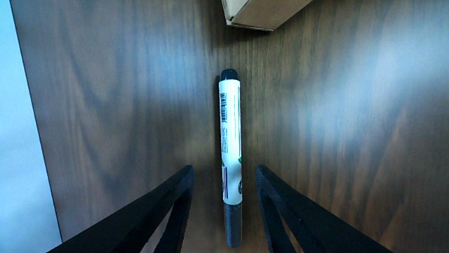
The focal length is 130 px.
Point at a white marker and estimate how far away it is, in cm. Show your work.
Location: (229, 99)
Opposite edges: (229, 68), (232, 205)
Span in the image = √((232 - 229)² + (205 - 68)²) = 137 px
Actual span ≈ 10.2 cm
Distance = focal length · actual span / span in the image = 130 · 10.2 / 137 = 9.7 cm
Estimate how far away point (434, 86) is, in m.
0.08
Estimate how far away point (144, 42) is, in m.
0.12
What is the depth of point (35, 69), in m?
0.15
